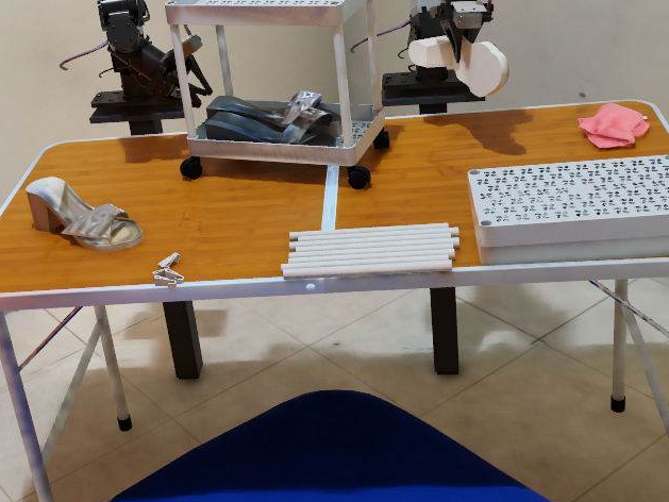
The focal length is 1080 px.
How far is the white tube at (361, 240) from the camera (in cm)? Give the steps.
True size ≈ 24.9 cm
Edge pixels: (289, 247), (450, 232)
Size in the image = √((450 - 289)² + (247 - 232)²) = 162 px
Depth = focal length × true size / size in the image = 1080 × 24.9 / 162 = 166.0 cm
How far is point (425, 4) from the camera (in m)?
2.111
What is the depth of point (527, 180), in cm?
167.5
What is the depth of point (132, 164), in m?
2.086
